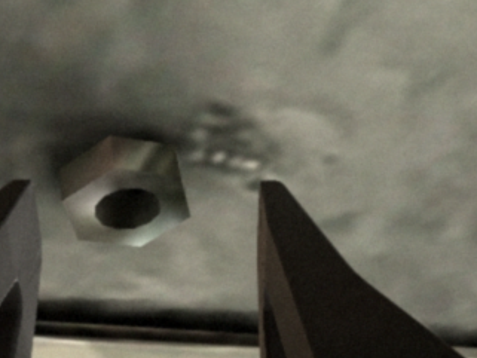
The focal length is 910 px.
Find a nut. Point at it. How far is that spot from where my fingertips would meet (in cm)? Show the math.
Where the fingertips would meet: at (148, 214), depth ≈ 13.0 cm
Nut: at (143, 223), depth ≈ 13.7 cm
Ahead = object depth − fingertip depth = 13.7 − 13.0 = 0.7 cm
Right of the fingertips ≈ -0.1 cm
Down from the fingertips ≈ 0.2 cm
Total distance = √(ahead² + right² + down²) = √(0.7² + (-0.1)² + 0.2²) = 0.7 cm
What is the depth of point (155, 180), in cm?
13.0
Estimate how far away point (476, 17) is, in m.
0.121
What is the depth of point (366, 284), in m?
0.091
